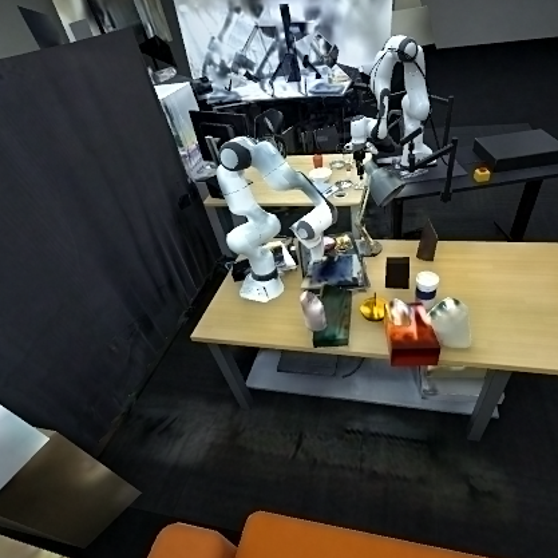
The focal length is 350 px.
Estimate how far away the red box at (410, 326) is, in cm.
138.4
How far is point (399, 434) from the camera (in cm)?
181.8
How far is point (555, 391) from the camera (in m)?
1.886
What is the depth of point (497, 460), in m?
1.670
